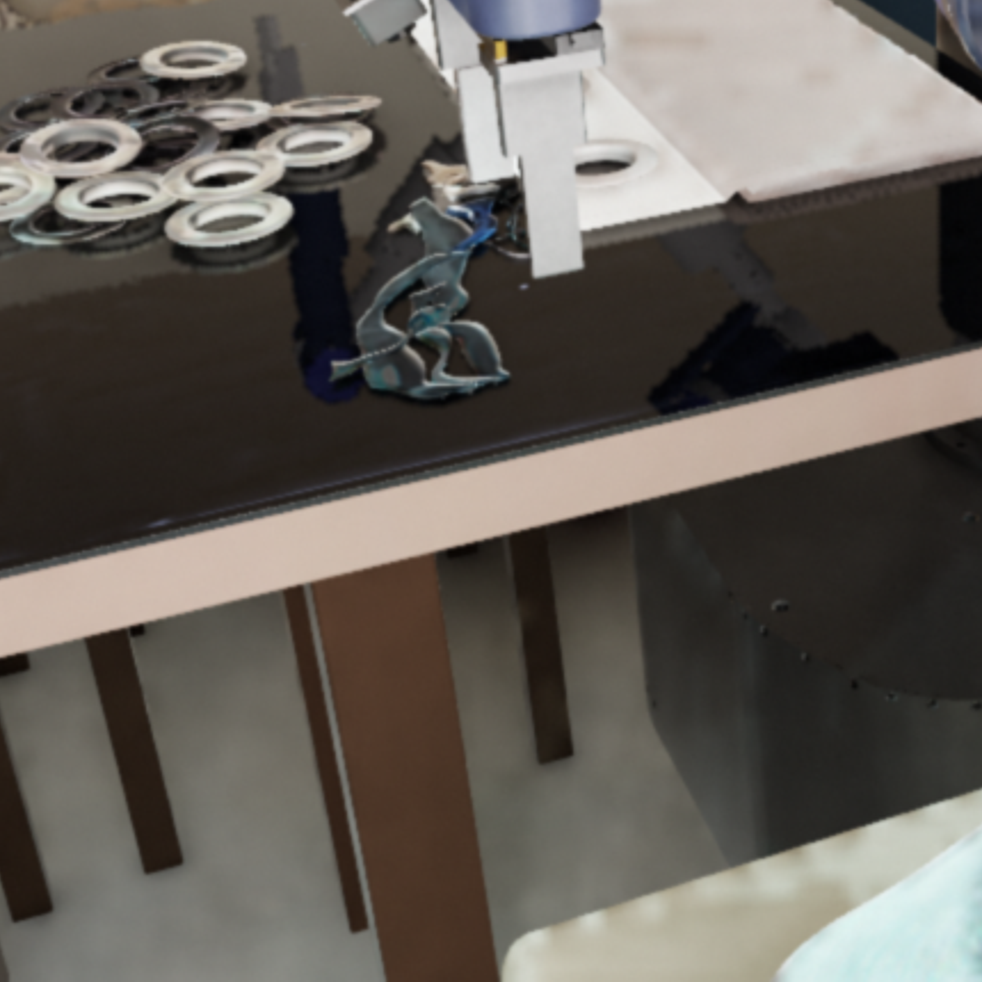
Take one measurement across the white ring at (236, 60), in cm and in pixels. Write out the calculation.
Actual size ~ 6.7 cm
Opposite edges: (139, 61), (246, 61)
Apparent size = 246 - 139 = 107 px
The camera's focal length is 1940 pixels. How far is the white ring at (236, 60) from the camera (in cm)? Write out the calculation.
Depth = focal length * actual size / apparent size = 1940 * 6.7 / 107 = 121.5 cm
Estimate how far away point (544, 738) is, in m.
1.76
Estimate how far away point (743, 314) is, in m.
0.89
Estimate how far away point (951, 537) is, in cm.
131.3
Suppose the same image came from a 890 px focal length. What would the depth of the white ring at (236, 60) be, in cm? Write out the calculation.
Depth = focal length * actual size / apparent size = 890 * 6.7 / 107 = 55.7 cm
